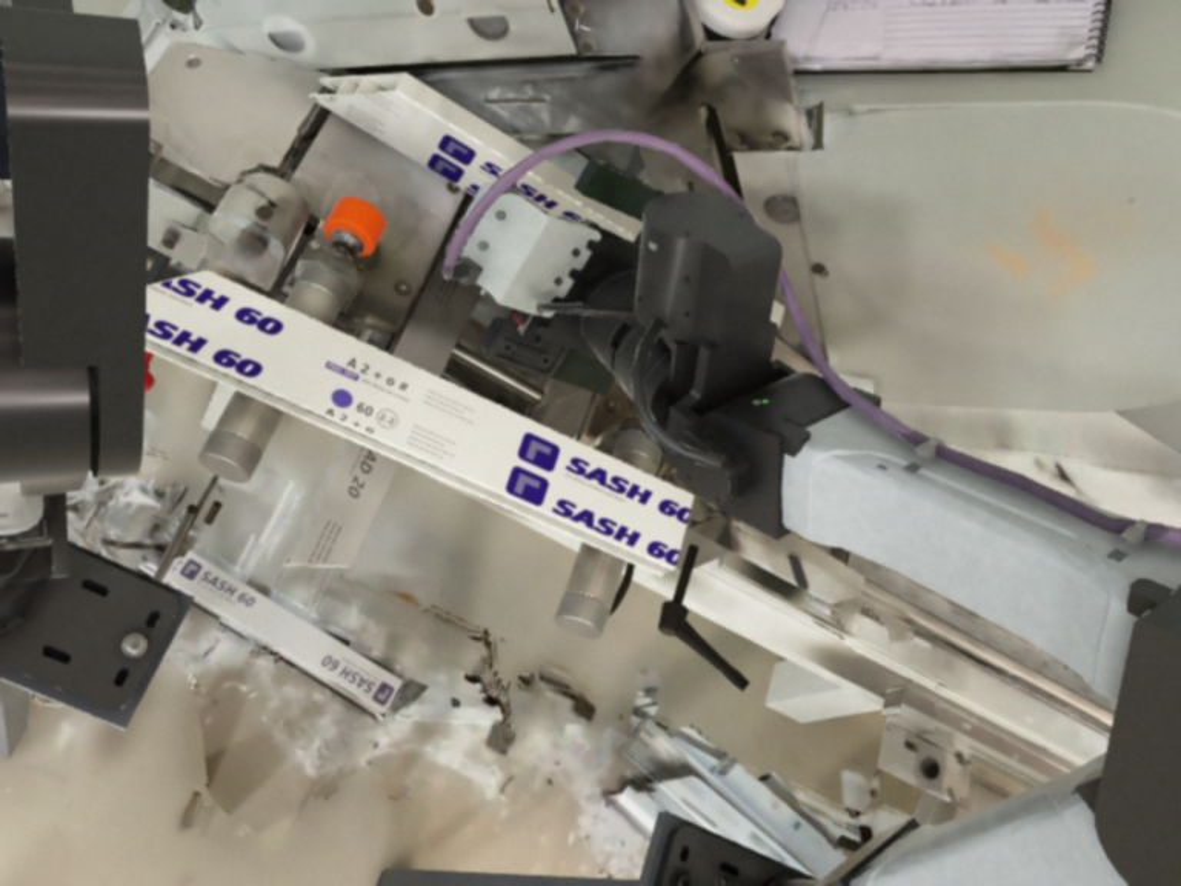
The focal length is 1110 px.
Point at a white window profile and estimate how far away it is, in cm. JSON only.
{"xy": [449, 419], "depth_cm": 69.0}
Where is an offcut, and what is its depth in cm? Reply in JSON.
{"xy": [234, 600], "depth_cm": 152.9}
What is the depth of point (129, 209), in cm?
23.6
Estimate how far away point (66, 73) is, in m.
0.219
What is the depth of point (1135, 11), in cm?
68.2
